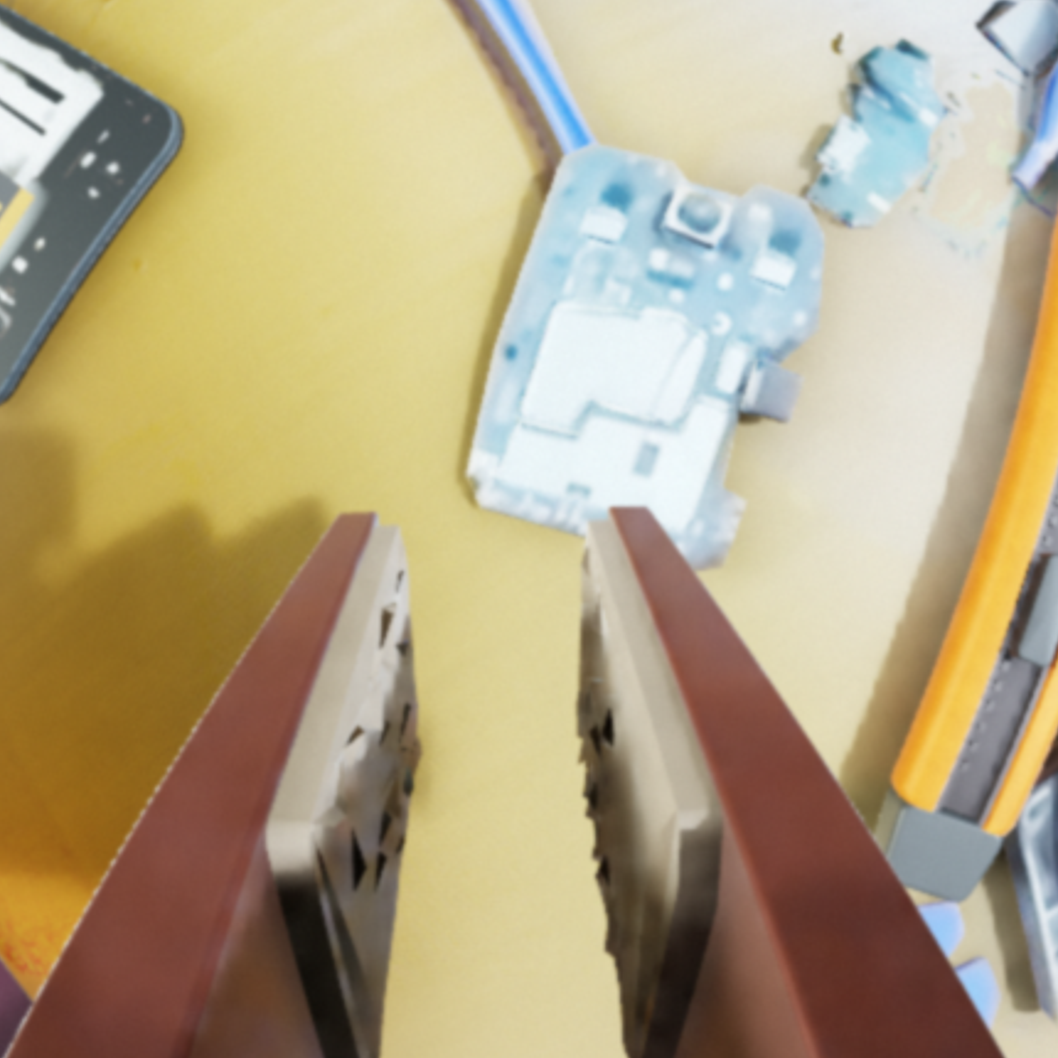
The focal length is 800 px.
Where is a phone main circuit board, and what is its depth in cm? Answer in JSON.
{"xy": [599, 335], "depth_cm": 12.9}
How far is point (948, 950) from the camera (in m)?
0.147
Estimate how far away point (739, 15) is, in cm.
12.6
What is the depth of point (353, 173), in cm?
13.5
